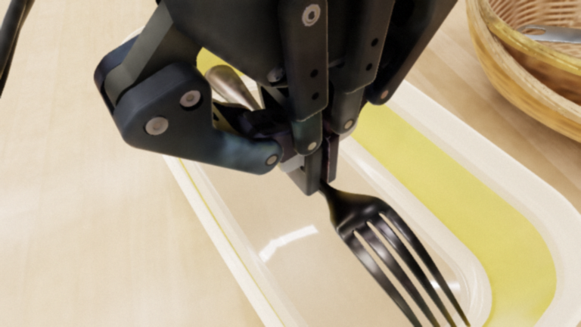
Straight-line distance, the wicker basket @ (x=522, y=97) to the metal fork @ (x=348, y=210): 145mm.
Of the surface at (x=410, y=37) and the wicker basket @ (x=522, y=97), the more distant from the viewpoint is the wicker basket @ (x=522, y=97).
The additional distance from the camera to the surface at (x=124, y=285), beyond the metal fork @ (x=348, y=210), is 29mm.
